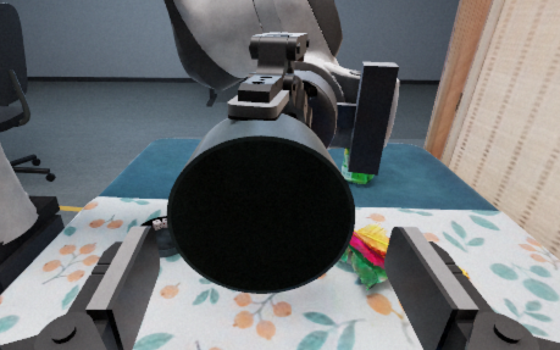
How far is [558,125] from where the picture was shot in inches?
23.30

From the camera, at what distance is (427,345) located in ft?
0.316

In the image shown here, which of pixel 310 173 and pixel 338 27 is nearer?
pixel 310 173

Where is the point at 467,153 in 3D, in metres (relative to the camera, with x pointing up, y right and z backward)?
(0.052, 0.427, -0.788)

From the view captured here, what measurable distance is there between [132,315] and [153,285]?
0.064ft

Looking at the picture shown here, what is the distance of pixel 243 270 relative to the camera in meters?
0.156

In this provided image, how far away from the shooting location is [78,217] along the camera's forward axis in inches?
19.35

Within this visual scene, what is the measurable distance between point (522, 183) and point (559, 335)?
0.371 meters

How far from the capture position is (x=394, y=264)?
0.117 metres

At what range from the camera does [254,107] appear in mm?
133

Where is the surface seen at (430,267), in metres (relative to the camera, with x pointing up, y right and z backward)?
(-0.027, 0.042, -0.098)

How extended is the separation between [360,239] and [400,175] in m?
0.314

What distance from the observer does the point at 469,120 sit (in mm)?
782

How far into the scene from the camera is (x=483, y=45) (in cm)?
73.2

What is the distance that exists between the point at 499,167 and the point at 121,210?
29.38 inches

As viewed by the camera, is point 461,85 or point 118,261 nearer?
point 118,261
